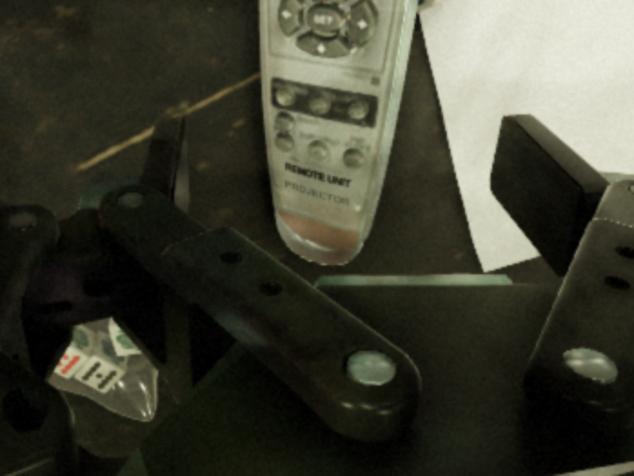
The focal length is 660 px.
the spot at pixel (x=269, y=469) z distance from camera = 7 cm
viewer distance to the silver remote seen at (x=353, y=57) = 19 cm
Euclidean distance the spot at pixel (x=573, y=416) to the silver remote seen at (x=353, y=57) = 14 cm
the spot at pixel (x=375, y=378) depth from viewpoint = 8 cm
more distant: the spot at pixel (x=138, y=99) or the spot at pixel (x=573, y=416) = The spot at pixel (x=138, y=99)
the spot at pixel (x=133, y=202) observed depth = 11 cm
range the spot at pixel (x=133, y=202) to the spot at pixel (x=375, y=378) = 6 cm
dist the spot at pixel (x=524, y=391) to the spot at pixel (x=269, y=469) = 3 cm
